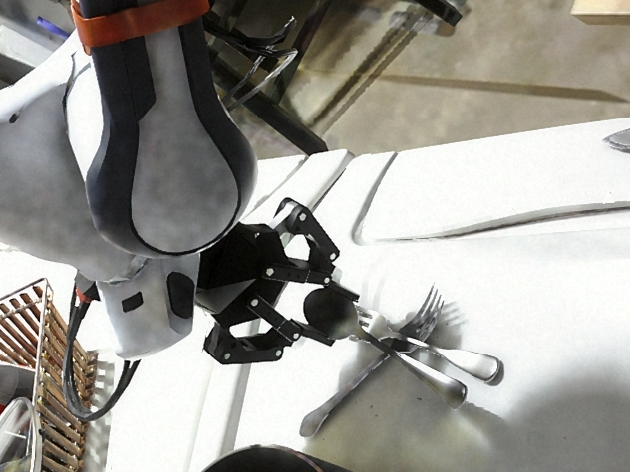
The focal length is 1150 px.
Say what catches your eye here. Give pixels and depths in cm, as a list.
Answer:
- white panel [524, 185]: 93.7 cm
- spoon [342, 324]: 91.9 cm
- silver utensil [457, 357]: 87.3 cm

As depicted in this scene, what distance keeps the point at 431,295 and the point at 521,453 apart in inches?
6.08

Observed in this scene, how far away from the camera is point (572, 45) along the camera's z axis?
6.964ft

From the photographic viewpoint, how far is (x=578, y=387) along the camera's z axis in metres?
0.800

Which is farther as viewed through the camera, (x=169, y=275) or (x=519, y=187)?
(x=519, y=187)

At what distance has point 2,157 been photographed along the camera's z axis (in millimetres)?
680

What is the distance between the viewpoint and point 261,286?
0.860 meters

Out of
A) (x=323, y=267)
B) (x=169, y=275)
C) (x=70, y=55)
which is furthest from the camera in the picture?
(x=323, y=267)

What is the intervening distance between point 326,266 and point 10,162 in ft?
0.956

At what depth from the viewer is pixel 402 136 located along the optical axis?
7.684 ft

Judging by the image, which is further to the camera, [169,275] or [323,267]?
[323,267]

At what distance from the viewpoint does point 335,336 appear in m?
0.917

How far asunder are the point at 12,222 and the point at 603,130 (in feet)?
1.606

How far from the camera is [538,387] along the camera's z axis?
32.33 inches

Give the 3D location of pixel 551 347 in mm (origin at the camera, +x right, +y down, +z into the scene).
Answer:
(164, 77, 825)

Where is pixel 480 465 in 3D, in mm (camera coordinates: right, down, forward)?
(116, 161, 832)

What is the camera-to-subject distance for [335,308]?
3.034 feet

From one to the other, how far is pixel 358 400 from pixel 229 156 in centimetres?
35.6
